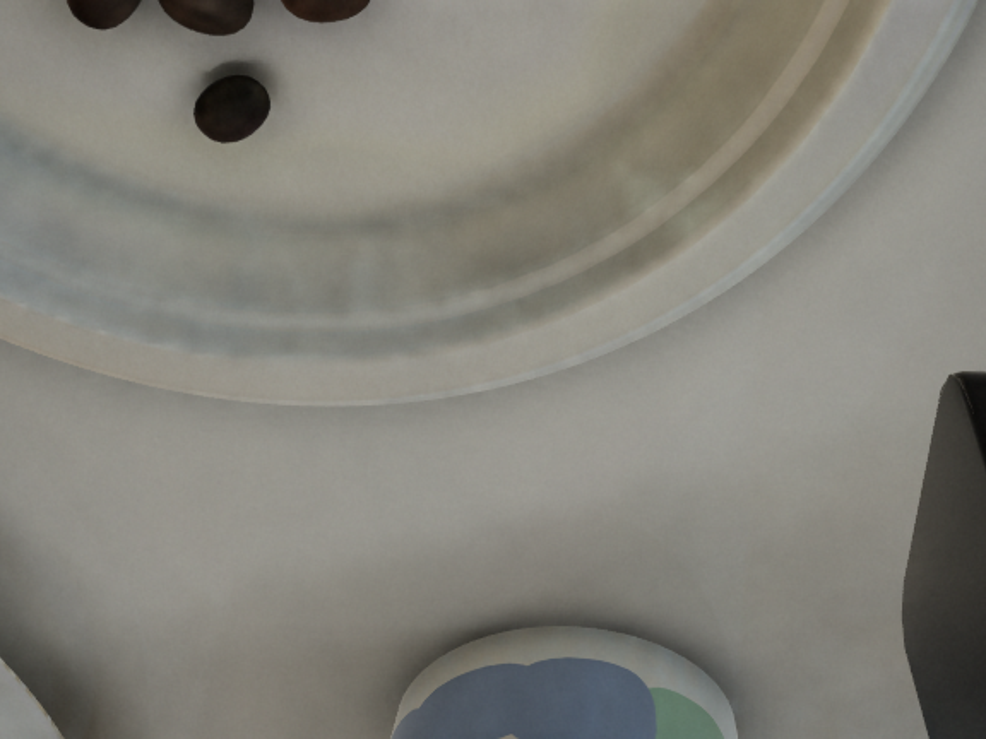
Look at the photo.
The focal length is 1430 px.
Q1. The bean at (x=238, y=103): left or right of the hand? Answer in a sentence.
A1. To center on the bean at (x=238, y=103), the arm must translate left.

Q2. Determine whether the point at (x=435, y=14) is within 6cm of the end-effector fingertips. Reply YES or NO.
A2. NO.

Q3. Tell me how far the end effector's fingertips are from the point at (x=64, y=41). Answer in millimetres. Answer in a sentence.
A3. The point at (x=64, y=41) sits 94mm from the gripper's fingertips.

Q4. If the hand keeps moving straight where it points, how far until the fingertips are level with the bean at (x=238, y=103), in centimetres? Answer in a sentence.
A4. To be level with the bean at (x=238, y=103), the gripper must still advance 7.6cm.

